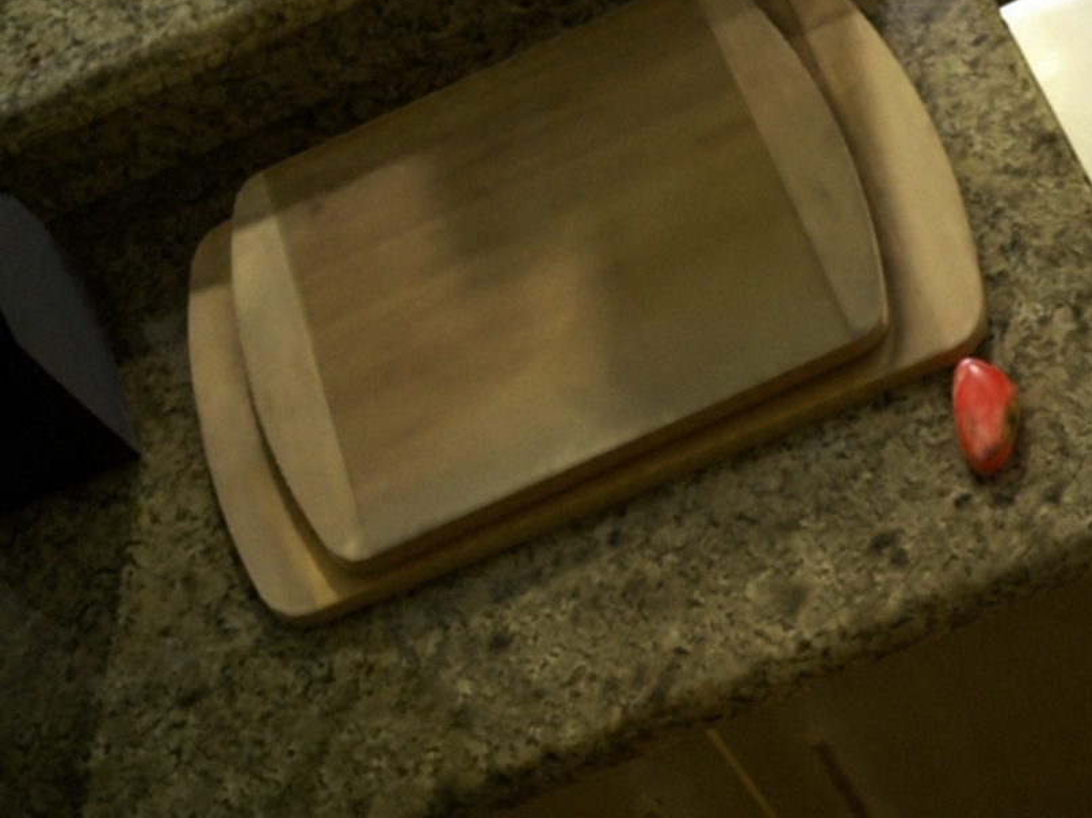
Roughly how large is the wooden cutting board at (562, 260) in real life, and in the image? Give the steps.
Real size ≈ 36.5 cm
Endpoints: (253, 398), (841, 136)
Size in the image = √((841 − 253)² + (398 − 136)²) = 644 px
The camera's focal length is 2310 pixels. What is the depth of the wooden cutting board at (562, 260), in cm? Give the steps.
Distance from the camera = focal length × real size / size in the image = 2310 × 36.5 / 644 = 130.9 cm
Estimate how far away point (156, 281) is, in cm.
142.5
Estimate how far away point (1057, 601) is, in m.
1.293
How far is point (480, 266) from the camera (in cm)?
132.0
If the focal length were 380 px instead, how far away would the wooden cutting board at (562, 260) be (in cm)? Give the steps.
Distance from the camera = focal length × real size / size in the image = 380 × 36.5 / 644 = 21.5 cm
